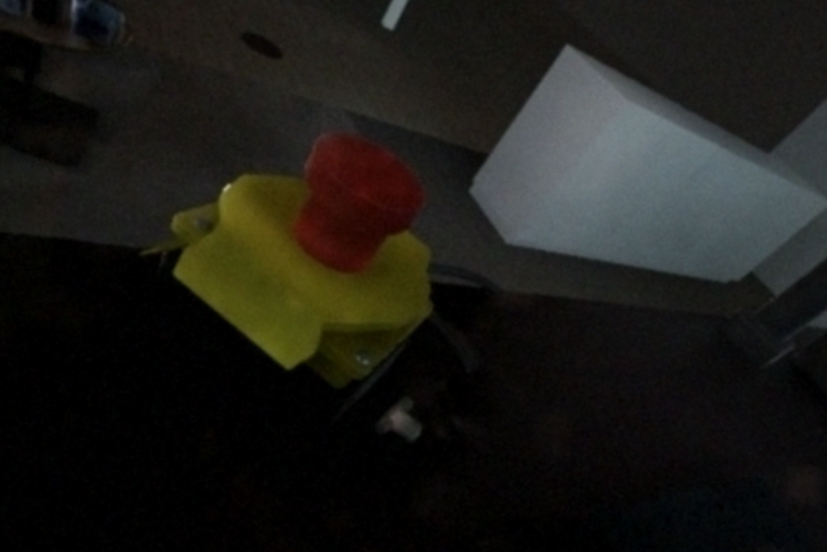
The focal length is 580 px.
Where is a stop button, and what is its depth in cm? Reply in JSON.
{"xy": [240, 287], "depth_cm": 17.6}
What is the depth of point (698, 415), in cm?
37.5
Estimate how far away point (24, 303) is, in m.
0.192
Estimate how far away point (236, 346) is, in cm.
20.3
